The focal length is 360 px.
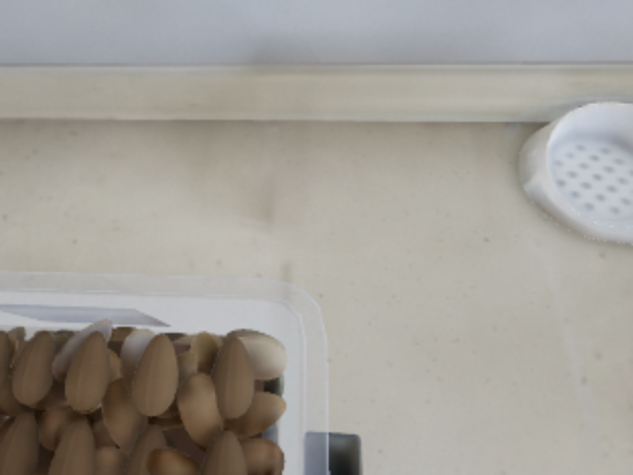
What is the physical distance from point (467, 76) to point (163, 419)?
292mm

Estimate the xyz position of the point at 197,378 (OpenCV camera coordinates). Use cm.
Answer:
(-3.8, 4.3, 10.7)

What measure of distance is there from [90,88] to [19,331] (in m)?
0.212

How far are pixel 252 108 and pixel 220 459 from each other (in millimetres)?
268

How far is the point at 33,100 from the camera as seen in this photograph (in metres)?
0.277

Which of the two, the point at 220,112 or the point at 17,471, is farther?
the point at 220,112

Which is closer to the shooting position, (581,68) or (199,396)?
(199,396)

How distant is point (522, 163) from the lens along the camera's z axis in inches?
12.12

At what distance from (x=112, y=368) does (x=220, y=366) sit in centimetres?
3.6

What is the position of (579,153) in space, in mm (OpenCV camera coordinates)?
(196, -66, 317)

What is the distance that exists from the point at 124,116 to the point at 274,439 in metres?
0.291

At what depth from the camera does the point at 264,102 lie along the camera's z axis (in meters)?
0.296

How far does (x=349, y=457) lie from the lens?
0.104 meters

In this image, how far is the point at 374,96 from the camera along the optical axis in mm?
298

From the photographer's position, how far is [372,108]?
0.311 m

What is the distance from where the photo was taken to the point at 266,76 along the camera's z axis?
270 mm

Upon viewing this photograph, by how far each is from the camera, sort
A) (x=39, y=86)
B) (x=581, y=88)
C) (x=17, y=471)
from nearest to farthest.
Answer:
1. (x=17, y=471)
2. (x=39, y=86)
3. (x=581, y=88)

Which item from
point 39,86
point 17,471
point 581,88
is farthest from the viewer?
point 581,88

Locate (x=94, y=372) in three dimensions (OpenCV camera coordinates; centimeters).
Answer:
(-7.0, 4.2, 10.3)

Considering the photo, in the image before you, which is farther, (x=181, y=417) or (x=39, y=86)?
(x=39, y=86)

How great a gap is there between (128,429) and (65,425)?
0.023 metres

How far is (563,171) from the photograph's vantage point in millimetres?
309

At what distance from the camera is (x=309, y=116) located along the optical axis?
0.312 metres
